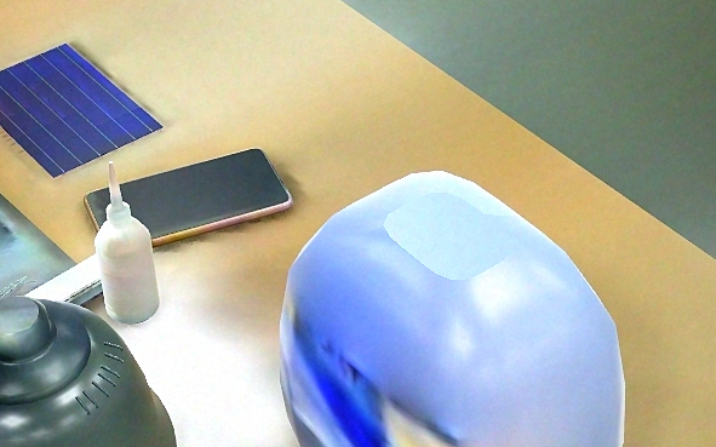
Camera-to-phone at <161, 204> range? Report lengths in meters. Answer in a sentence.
From the lens, the phone at <161, 204> is about 1.48 metres away.
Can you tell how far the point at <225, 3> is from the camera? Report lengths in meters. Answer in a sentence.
The distance between the lens and the point at <225, 3> is 1.73 metres.
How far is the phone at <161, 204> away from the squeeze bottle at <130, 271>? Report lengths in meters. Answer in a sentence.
Between the phone at <161, 204> and the squeeze bottle at <130, 271>, the distance is 0.14 metres.
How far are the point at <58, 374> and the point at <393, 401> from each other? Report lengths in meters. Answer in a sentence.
The vector from the point at <58, 374> to the point at <393, 401> has a length of 0.22 metres.
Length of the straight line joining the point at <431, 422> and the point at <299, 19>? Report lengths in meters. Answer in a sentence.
Between the point at <431, 422> and the point at <299, 19>, the distance is 0.69 metres.
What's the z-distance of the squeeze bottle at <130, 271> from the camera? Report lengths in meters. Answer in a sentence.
Along the camera's viewing axis, the squeeze bottle at <130, 271> is 1.35 metres out.
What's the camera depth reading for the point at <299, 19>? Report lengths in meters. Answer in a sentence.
The z-distance from the camera to the point at <299, 19> is 1.70 metres.
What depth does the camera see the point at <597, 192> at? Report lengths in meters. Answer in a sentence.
From where the picture was taken, the point at <597, 192> is about 1.49 metres away.
